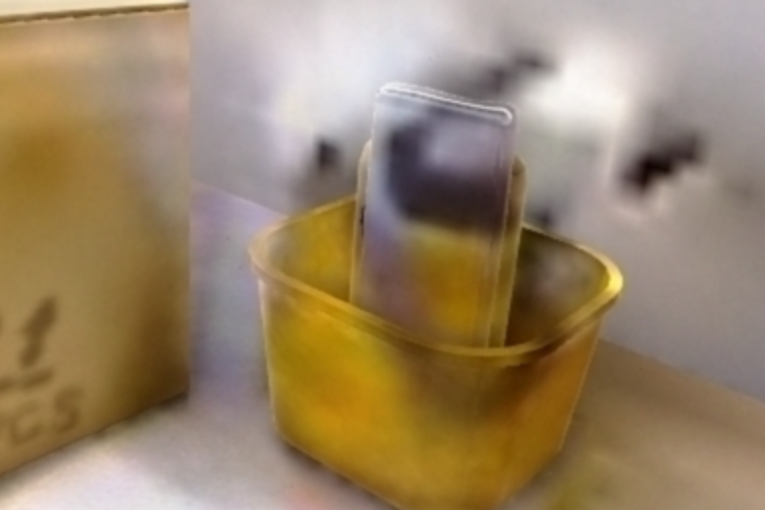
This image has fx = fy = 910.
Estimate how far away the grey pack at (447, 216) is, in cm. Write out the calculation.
Real size ≈ 7.1 cm
Edge pixels: (366, 205), (505, 225)
Size in pixels = sqrt((505 - 366)^2 + (225 - 205)^2) = 140 px
Depth = focal length * real size / size in pixels = 910 * 7.1 / 140 = 46.1 cm
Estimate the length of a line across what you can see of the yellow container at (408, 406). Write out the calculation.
Real size ≈ 17.9 cm
Edge pixels: (259, 287), (573, 409)
Size in pixels = sqrt((573 - 259)^2 + (409 - 287)^2) = 337 px
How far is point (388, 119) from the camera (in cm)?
43.0
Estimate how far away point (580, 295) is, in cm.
52.1
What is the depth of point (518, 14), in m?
0.633
